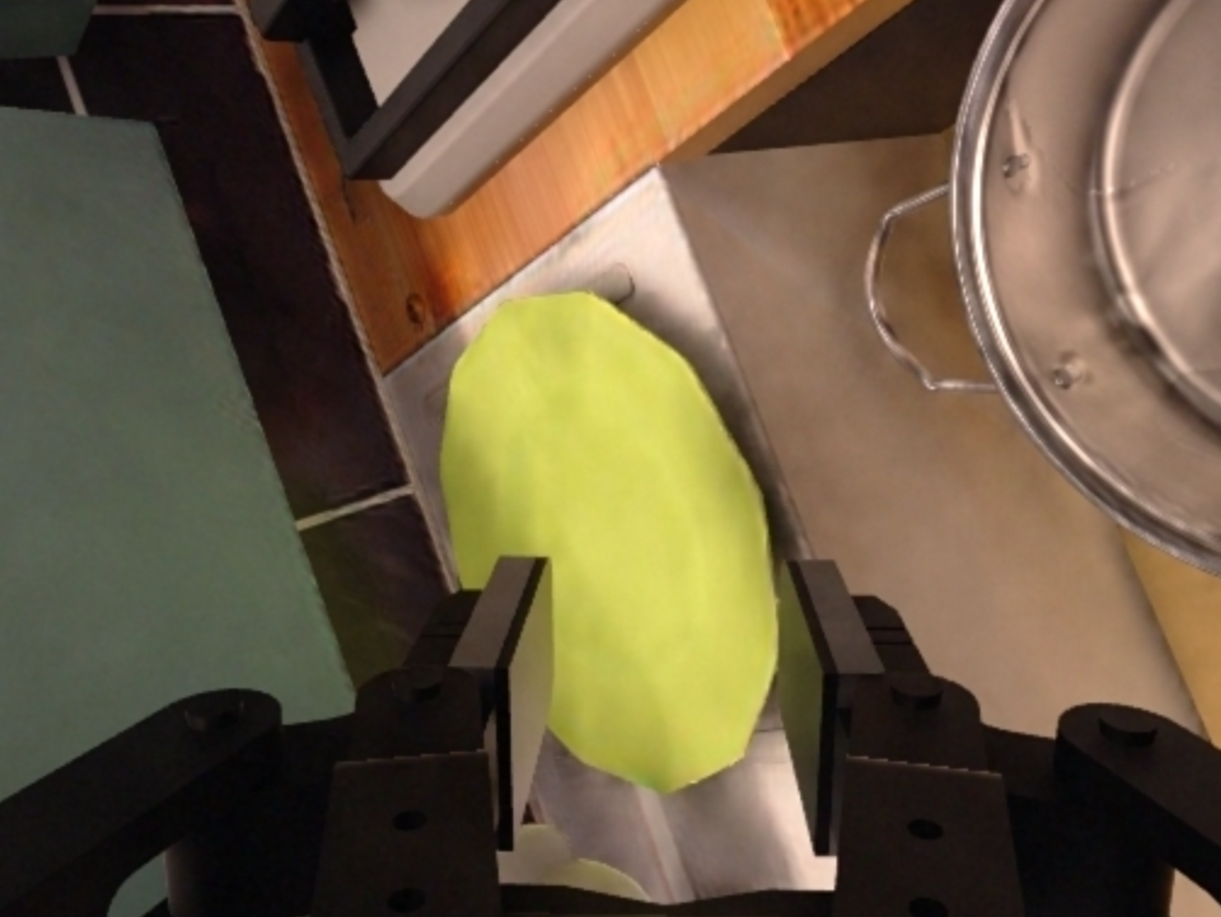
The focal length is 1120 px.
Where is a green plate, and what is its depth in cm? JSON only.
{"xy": [541, 390], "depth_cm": 22.3}
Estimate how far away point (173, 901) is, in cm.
10.6
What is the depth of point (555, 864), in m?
0.197
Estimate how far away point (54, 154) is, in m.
0.216
